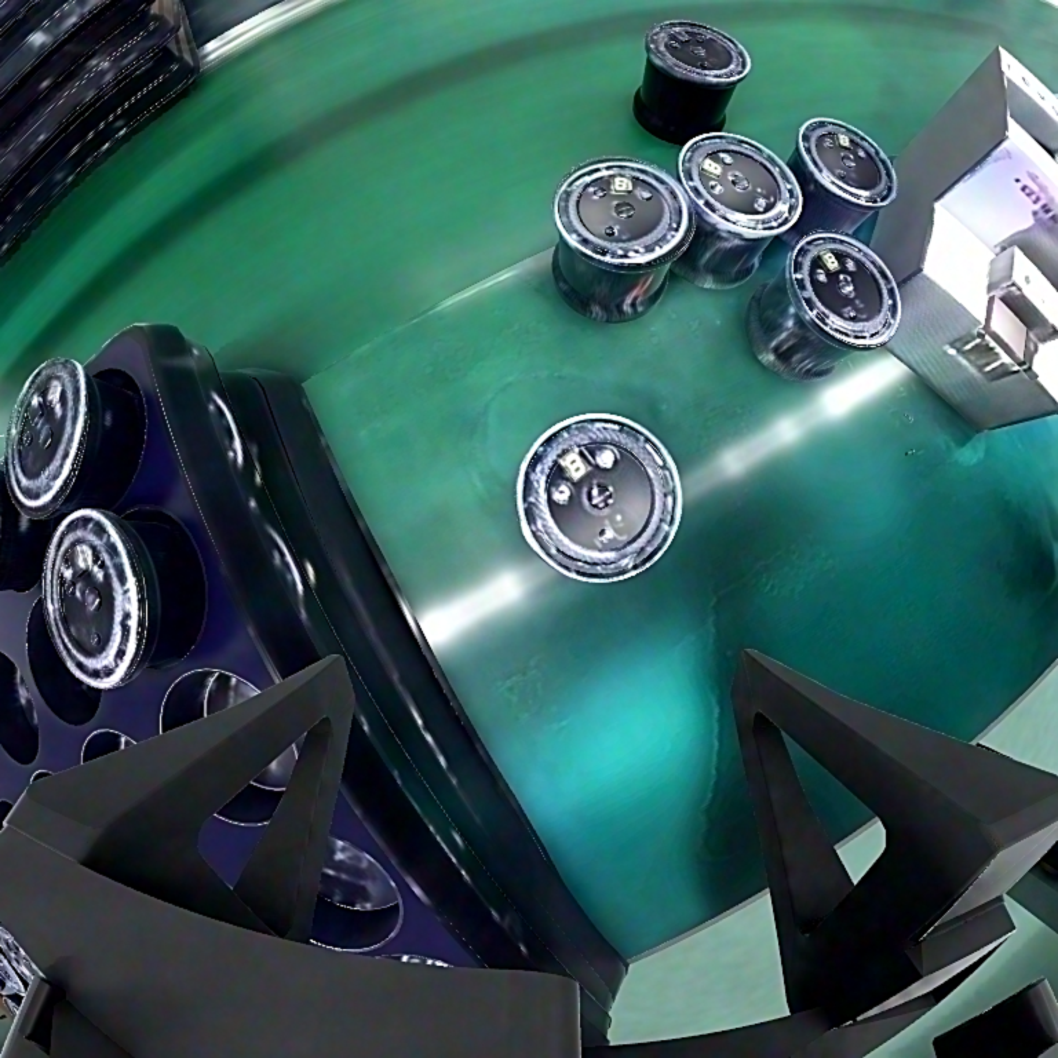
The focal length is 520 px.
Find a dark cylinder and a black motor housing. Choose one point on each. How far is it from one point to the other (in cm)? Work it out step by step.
Dark cylinder: pixel (630, 515), depth ≈ 22.0 cm
Black motor housing: pixel (693, 73), depth ≈ 22.7 cm
Gap across the image ≈ 28.4 cm
Depth gap = 22.7 − 22.0 = 0.7 cm
Straight-line distance = √(gap across the image² + depth gap²) = √(28.4² + 0.7²) = 28.4 cm
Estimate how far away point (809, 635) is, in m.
0.285
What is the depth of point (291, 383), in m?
0.287
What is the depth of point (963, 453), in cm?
28.4
